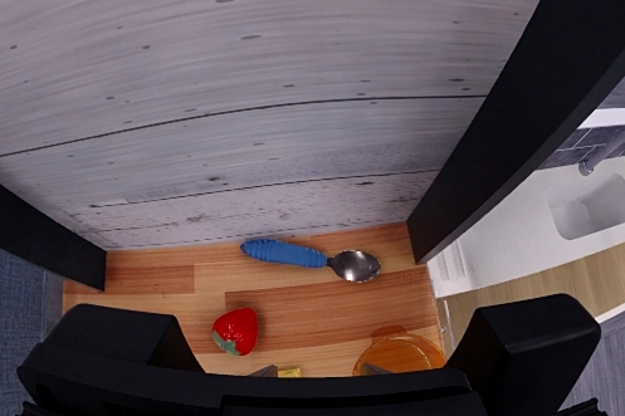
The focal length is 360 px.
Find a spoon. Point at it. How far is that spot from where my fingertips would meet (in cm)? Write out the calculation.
Where the fingertips would meet: pixel (319, 372), depth ≈ 14.1 cm
Spoon: pixel (276, 253), depth ≈ 33.3 cm
Forward = object depth - fingertip depth = 33.3 - 14.1 = 19.2 cm
Right of the fingertips ≈ -3.8 cm
Down from the fingertips ≈ -0.9 cm
Distance = √(forward² + right² + down²) = √(19.2² + (-3.8)² + (-0.9)²) = 19.6 cm
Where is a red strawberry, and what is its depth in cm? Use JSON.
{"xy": [234, 341], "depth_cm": 27.6}
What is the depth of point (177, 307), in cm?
32.2
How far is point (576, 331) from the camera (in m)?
0.039
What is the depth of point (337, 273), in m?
0.337
